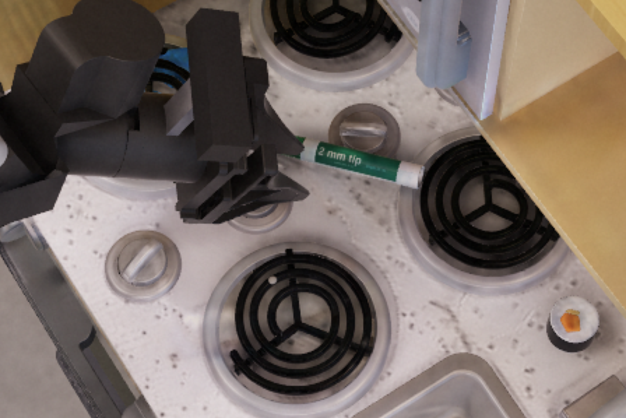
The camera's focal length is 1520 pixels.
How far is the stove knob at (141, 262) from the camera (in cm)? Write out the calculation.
Physical span ≈ 3.5 cm
Opposite edges: (118, 267), (167, 257)
Span in pixels = √((167 − 118)² + (267 − 257)²) = 50 px
Depth = focal length × physical span ÷ span in pixels = 1520 × 3.5 ÷ 50 = 106.4 cm
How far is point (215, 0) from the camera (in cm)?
118.9
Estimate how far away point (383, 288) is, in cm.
108.8
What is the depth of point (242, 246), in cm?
109.8
